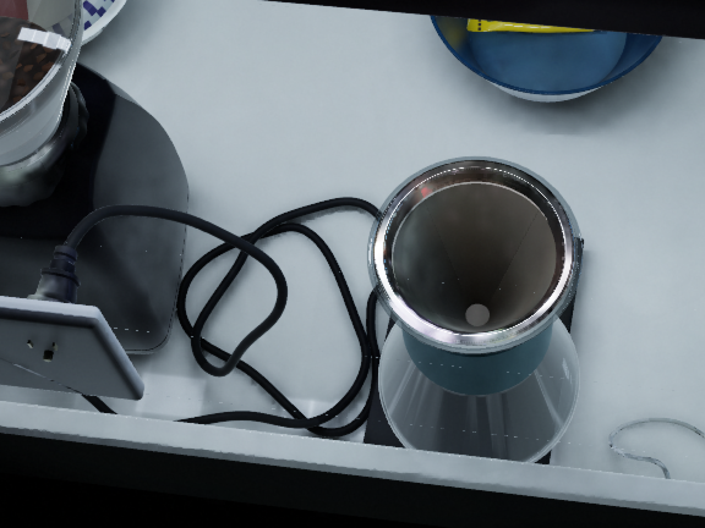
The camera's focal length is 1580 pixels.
3D distance between point <449, 456> and the black power cord at <309, 424> ... 132 mm
the white bowl at <94, 31> depth estimate ... 1132 mm
the blue bowl at <544, 62> depth estimate ... 1152 mm
measured depth of the black power cord at <309, 424> ... 1038 mm
estimated 3D distance, the wall socket at <5, 324> to point <426, 220> ... 237 mm
sensor-to-wall socket at <5, 324> distance ... 772 mm
closest to lens, point <426, 220> or point <372, 208> ... point <426, 220>
